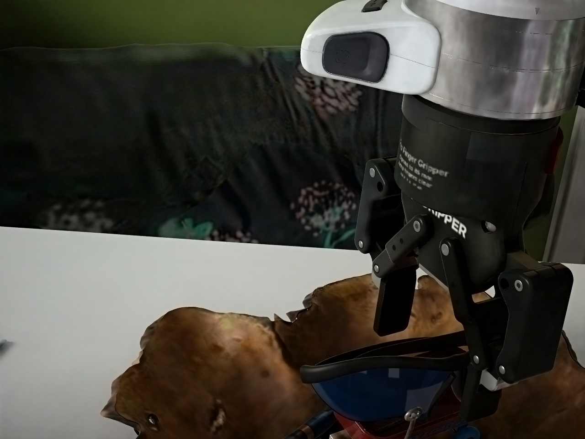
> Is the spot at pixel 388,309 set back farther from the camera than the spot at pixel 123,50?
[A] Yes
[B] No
B
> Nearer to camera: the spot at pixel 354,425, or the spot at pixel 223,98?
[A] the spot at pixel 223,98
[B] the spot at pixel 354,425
B
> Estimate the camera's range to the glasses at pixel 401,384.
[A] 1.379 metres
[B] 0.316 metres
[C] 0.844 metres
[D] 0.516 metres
D
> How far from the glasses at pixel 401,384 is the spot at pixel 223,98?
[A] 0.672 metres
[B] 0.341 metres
A
